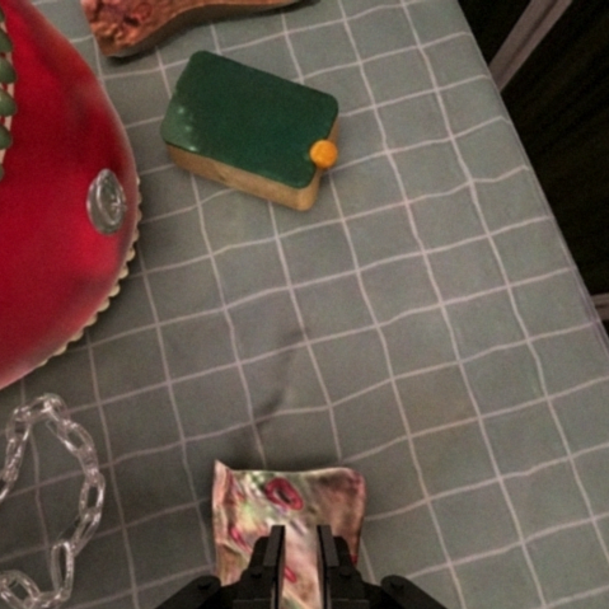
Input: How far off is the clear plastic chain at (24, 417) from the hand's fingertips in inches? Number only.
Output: 7.4
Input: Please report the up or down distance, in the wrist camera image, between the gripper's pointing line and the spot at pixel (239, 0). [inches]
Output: up: 13.9
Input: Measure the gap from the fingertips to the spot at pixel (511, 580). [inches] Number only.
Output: 5.8
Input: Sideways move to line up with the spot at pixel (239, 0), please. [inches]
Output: left: 1.8
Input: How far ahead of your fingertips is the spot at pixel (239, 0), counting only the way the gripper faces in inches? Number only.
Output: 1.3
